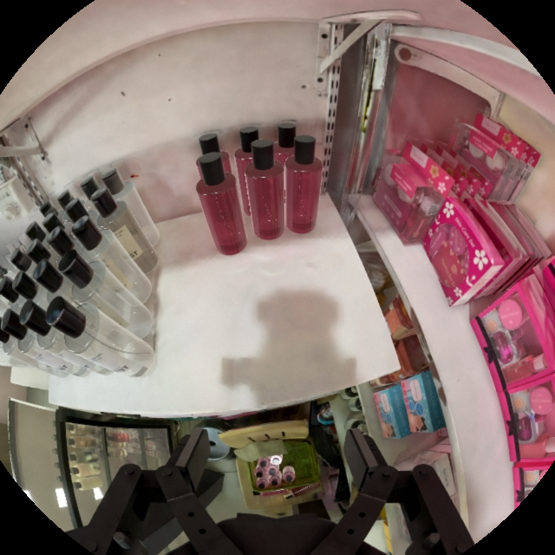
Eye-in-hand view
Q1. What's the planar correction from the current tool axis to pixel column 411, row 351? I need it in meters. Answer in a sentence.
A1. Aligning the claw with pixel column 411, row 351 in the gripper's frame takes 0.294 m to the right and 0.068 m down.

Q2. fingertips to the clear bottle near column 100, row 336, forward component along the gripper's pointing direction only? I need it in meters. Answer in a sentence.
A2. In the gripper's forward direction, the gap from the tips to the clear bottle near column 100, row 336 measures 0.045 m.

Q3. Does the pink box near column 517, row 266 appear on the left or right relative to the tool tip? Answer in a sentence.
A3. Horizontally, the pink box near column 517, row 266 is offset from the gripper to the right.

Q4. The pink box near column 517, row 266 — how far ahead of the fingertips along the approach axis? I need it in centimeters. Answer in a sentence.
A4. Ignoring sideways offset, the pink box near column 517, row 266 is ahead of the fingertips along the gripper's axis by 10.6 cm.

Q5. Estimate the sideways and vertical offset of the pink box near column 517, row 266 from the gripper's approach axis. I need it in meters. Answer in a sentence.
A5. To line the gripper up with the pink box near column 517, row 266 in its own frame, it should move 0.387 m to the right and 0.116 m up.

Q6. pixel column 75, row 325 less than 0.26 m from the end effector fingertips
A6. yes

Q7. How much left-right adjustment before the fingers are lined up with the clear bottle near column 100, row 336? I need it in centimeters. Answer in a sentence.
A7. The lateral move that lines the hand up with the clear bottle near column 100, row 336 is 16.5 cm to the left.

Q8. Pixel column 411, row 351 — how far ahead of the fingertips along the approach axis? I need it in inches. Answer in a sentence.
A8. To be level with pixel column 411, row 351, the gripper must still advance 12.0 in.

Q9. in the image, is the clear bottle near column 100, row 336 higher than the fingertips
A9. Yes.

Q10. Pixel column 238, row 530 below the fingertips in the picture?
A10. Yes.

